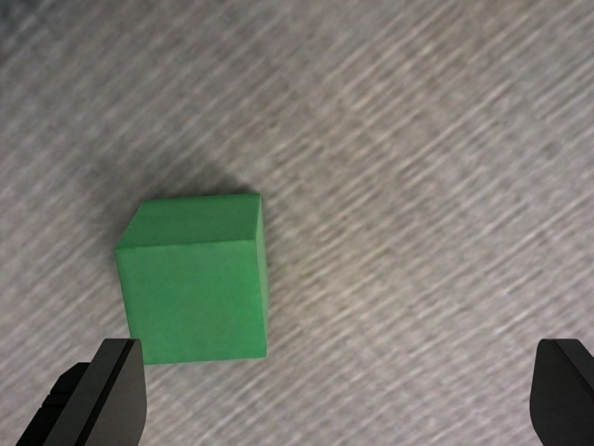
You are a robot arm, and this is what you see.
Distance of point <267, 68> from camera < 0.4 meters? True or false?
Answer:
true
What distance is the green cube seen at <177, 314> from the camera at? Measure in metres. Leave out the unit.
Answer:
0.232
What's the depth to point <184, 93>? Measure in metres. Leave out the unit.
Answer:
0.253
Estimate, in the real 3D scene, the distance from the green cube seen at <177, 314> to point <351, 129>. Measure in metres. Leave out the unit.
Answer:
0.102
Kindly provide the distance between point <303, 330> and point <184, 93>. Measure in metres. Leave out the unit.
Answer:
0.121
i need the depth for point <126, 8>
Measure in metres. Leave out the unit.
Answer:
0.240
